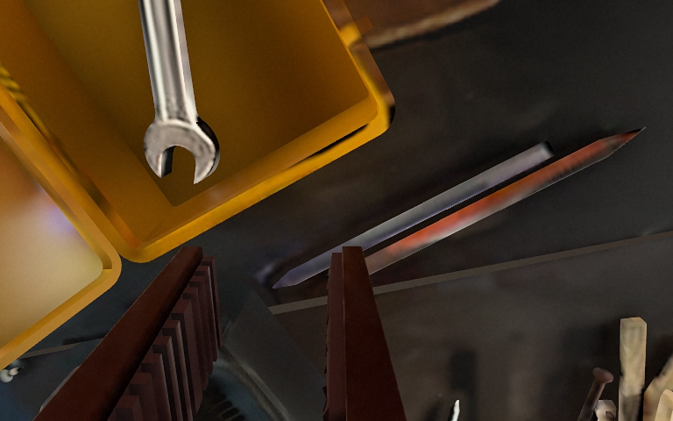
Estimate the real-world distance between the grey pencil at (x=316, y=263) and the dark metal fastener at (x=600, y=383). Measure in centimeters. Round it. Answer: 14
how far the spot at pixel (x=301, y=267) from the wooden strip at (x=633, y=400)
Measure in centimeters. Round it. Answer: 16
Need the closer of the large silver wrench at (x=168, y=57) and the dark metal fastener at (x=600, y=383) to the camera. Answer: large silver wrench
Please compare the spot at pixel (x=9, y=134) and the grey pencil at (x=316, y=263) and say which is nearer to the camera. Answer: spot at pixel (x=9, y=134)
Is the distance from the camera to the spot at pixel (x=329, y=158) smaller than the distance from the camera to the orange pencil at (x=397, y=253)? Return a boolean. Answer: True
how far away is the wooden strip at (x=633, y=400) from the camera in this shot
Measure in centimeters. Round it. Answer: 21
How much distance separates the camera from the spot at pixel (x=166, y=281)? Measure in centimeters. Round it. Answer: 8
